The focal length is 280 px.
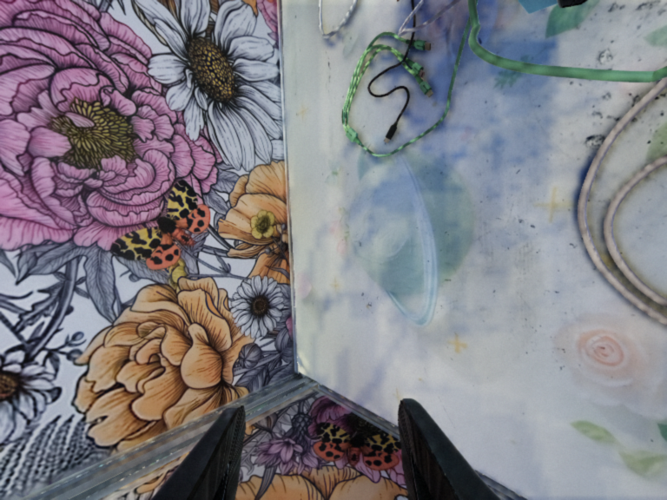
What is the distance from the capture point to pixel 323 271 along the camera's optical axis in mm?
517

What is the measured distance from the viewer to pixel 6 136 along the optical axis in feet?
1.12

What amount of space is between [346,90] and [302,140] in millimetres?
127

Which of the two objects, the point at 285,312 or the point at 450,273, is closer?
the point at 450,273

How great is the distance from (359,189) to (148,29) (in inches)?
16.15

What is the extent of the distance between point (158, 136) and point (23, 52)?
158mm

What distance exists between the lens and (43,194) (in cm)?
36.3

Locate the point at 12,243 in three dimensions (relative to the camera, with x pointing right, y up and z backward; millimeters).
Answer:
(-396, 8, -346)

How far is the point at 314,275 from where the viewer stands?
53.6cm

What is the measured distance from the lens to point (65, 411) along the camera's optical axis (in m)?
0.38

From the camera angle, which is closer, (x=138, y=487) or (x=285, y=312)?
(x=138, y=487)

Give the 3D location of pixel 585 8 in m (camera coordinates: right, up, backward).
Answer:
(0.218, 0.209, -0.243)

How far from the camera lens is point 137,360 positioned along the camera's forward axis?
0.44 m

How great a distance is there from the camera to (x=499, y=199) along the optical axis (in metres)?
0.30

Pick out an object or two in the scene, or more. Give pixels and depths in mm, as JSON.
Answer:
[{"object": "gray charging cable", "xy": [440, 12], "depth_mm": 256}, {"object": "green charging cable", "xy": [476, 45], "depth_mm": 135}, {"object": "black charging cable", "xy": [387, 139], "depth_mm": 391}, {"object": "round socket cord", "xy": [649, 95], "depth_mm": 213}]

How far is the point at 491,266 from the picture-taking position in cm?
31.3

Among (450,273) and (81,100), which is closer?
(450,273)

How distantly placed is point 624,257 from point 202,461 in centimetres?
32.9
